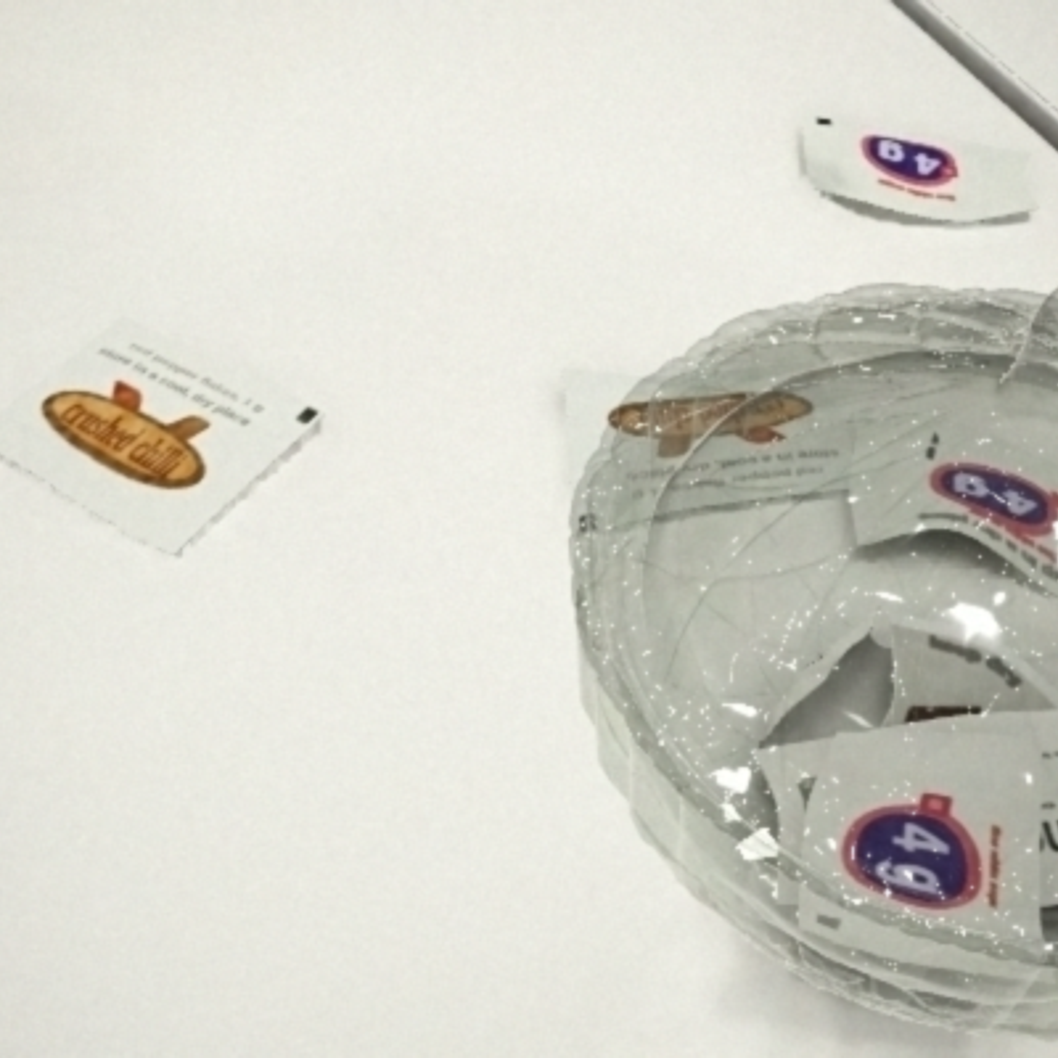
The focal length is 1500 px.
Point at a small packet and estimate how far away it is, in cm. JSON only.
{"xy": [932, 183], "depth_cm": 37.3}
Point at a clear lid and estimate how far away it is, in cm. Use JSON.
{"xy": [929, 646], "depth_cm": 19.0}
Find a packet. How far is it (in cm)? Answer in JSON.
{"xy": [141, 424], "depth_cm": 32.2}
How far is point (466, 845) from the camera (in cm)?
25.6
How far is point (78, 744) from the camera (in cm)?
27.0
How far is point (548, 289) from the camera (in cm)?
35.4
